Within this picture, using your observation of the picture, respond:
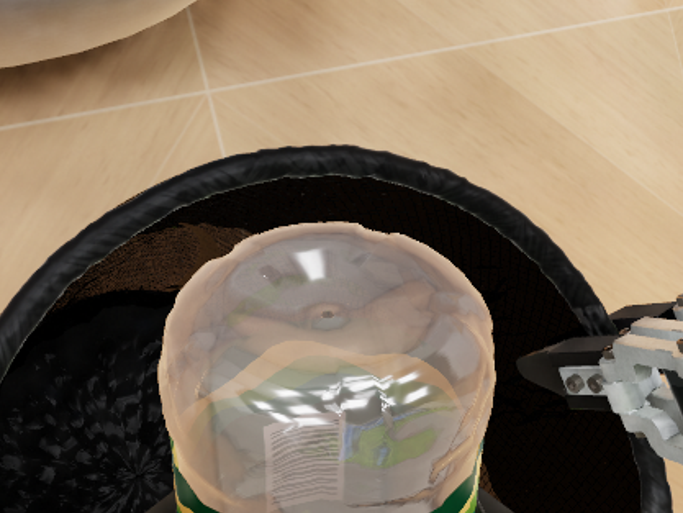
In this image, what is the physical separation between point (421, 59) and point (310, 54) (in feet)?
0.29

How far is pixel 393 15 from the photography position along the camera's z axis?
77.0 centimetres

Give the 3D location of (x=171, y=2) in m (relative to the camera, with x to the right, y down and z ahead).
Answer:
(-0.090, -0.134, 0.556)

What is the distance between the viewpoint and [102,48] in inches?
26.88

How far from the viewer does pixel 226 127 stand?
71.2cm

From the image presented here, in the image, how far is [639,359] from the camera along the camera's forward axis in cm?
29.1

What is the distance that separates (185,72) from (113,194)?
9.6 cm

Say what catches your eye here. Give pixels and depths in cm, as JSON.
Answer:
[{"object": "clear plastic bottle", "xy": [302, 458], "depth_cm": 15.0}]

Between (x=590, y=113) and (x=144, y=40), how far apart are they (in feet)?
1.16

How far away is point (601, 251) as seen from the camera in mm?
825

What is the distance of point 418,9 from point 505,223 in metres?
0.48

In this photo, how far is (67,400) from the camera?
0.52m

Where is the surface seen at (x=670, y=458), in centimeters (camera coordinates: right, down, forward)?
(9.2, 5.6, 29.9)

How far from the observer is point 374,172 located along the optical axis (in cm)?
31.0

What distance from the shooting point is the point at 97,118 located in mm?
678
